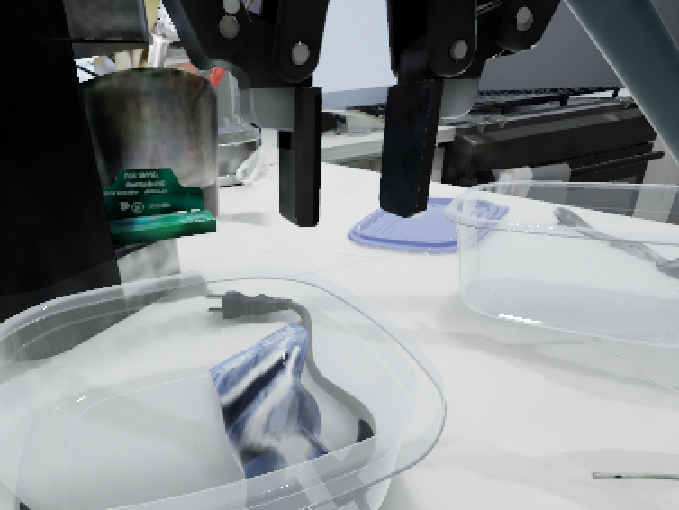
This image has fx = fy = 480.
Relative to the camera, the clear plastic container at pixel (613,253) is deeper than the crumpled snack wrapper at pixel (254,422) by 0.082 m.
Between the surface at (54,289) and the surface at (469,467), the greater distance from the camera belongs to the surface at (54,289).
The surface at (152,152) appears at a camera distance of 0.477 m.
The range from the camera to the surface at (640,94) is 0.115 m.
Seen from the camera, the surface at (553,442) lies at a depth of 0.213 m.
